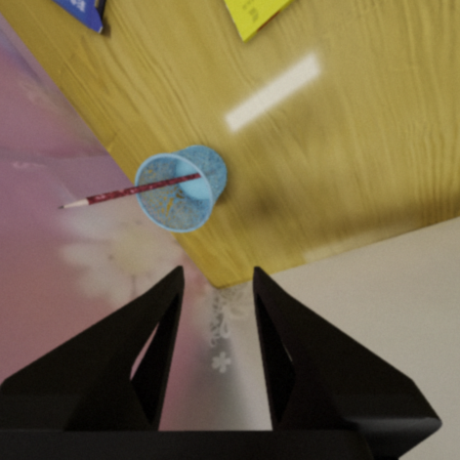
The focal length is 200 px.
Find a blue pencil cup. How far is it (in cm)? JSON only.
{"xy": [198, 188], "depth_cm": 30.9}
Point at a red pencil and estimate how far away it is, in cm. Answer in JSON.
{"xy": [92, 200], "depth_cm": 18.2}
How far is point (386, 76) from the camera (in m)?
0.21
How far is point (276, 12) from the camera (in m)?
0.20
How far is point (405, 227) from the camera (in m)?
0.28
